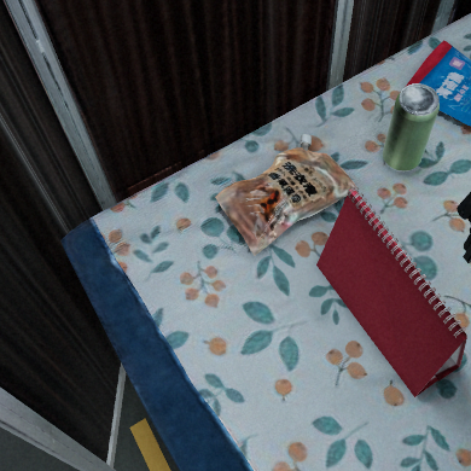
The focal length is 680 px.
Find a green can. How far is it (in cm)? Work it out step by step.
Location: (413, 105)
Opposite edges: (390, 120), (429, 134)
Size in the image = sqrt((429 - 390)^2 + (134 - 120)^2) = 41 px
True size ≈ 5.3 cm
Depth = focal length * true size / size in the image = 680 * 5.3 / 41 = 87.9 cm
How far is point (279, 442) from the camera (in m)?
0.79
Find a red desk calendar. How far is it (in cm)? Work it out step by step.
Location: (393, 321)
Opposite edges: (334, 222), (448, 374)
Size in the image = sqrt((448 - 334)^2 + (374 - 222)^2) = 190 px
True size ≈ 23.0 cm
Depth = focal length * true size / size in the image = 680 * 23.0 / 190 = 82.3 cm
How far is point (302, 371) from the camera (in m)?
0.83
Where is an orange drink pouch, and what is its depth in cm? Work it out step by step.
Location: (279, 187)
Opposite edges: (269, 167), (302, 218)
Size in the image = sqrt((302 - 269)^2 + (218 - 167)^2) = 61 px
True size ≈ 8.8 cm
Depth = focal length * true size / size in the image = 680 * 8.8 / 61 = 98.1 cm
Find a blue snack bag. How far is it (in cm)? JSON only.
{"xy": [453, 77], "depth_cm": 99.8}
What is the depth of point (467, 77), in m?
0.99
